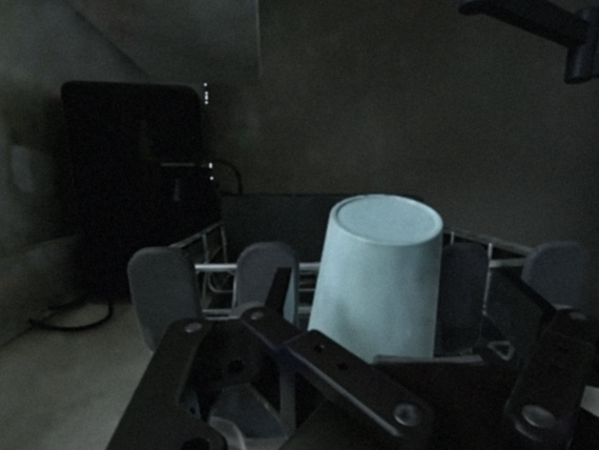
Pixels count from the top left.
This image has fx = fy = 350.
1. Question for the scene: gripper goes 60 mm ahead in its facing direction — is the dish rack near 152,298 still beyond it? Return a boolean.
false
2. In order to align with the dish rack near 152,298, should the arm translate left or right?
left
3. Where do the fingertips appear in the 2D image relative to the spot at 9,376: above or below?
above
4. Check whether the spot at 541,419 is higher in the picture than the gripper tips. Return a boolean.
false
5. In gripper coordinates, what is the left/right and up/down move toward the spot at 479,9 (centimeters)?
right 14.6 cm; up 18.0 cm
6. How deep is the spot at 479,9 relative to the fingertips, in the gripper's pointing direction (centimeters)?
32.6 cm
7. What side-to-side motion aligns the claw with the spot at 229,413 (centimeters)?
left 10.0 cm
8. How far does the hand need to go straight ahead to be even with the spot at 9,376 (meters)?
0.108 m
